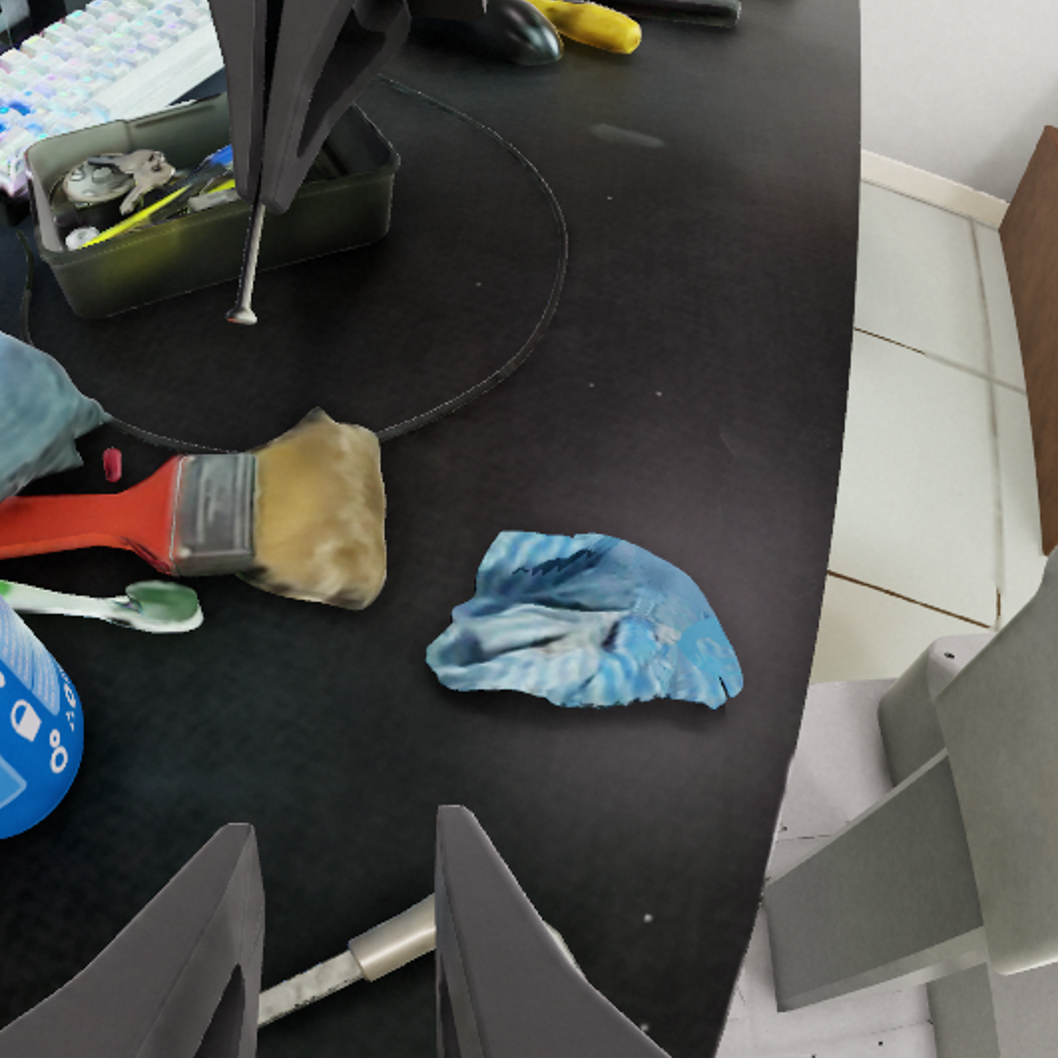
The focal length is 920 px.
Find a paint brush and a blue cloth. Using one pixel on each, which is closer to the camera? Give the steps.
Paint brush: at (287, 497), depth ≈ 30.3 cm
Blue cloth: at (568, 648), depth ≈ 27.2 cm
Comparison: 27.2 < 30.3
Closer to the camera: blue cloth
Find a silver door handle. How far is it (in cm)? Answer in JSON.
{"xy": [411, 923], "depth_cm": 22.1}
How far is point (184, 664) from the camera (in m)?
0.283
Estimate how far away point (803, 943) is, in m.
0.620
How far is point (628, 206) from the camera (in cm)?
42.7
